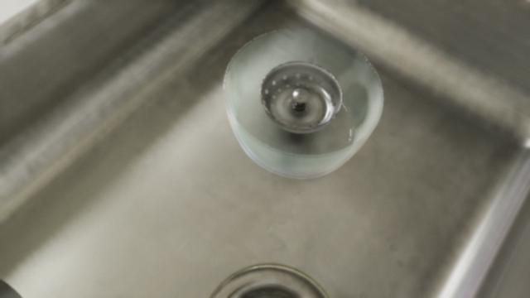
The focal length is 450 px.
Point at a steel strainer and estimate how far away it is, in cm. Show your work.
Location: (286, 103)
Edge pixels: (260, 97), (342, 97)
Apparent span = 342 - 260 = 82 px
Physical span: about 8.1 cm
Depth = focal length * physical span / apparent span = 450 * 8.1 / 82 = 44.5 cm
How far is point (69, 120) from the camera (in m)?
0.445
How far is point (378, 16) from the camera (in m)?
0.532
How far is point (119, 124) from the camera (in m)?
0.467
